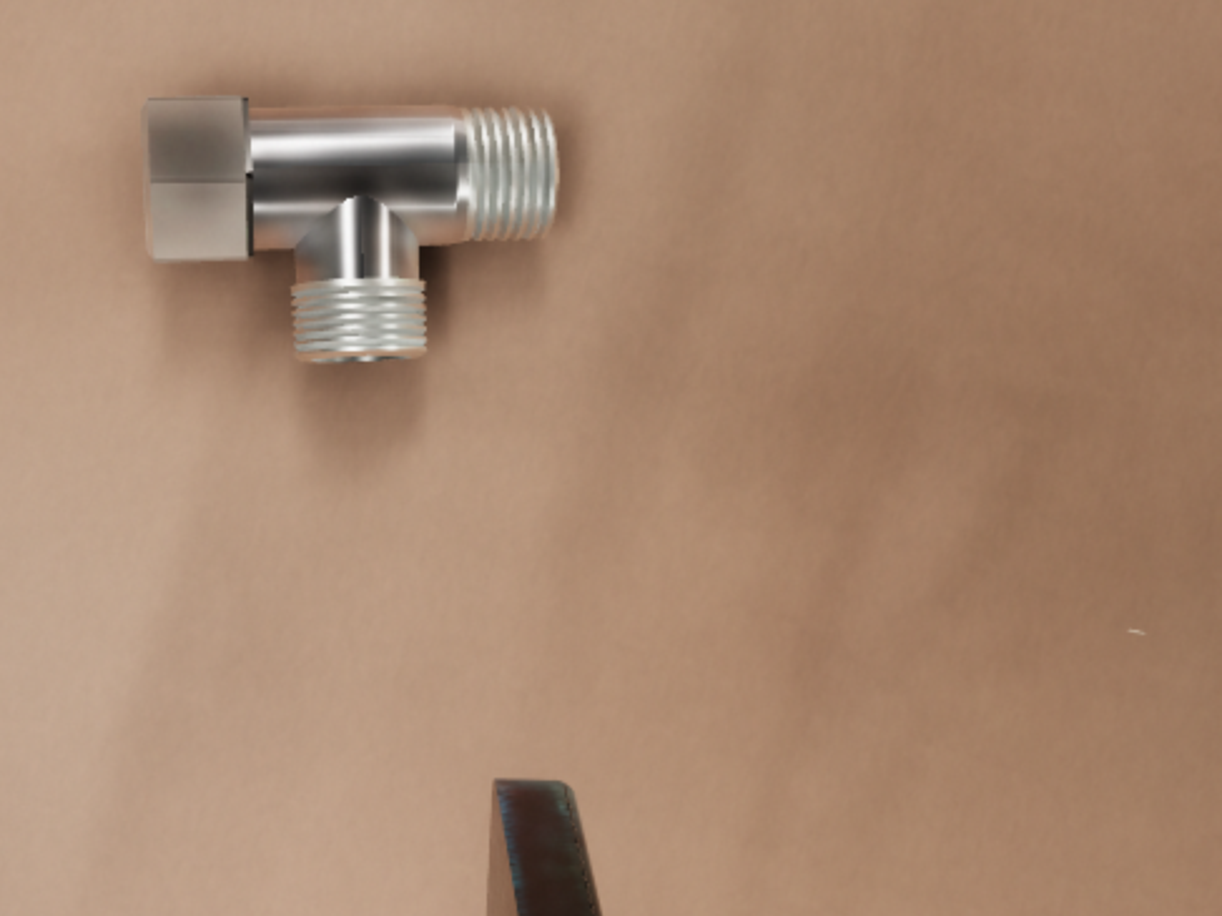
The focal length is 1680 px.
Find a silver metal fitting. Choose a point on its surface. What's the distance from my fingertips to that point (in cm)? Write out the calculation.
Where the fingertips would meet: at (247, 862), depth ≈ 16.1 cm
Silver metal fitting: at (232, 174), depth ≈ 22.8 cm
Forward = object depth − fingertip depth = 22.8 − 16.1 = 6.7 cm
Right of the fingertips ≈ -0.8 cm
Down from the fingertips ≈ -7.6 cm
Straight-line distance = √(forward² + right² + down²) = √(6.7² + (-0.8)² + (-7.6)²) = 10.2 cm
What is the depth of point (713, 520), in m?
0.25
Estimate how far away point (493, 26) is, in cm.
25.8
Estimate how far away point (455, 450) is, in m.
0.25
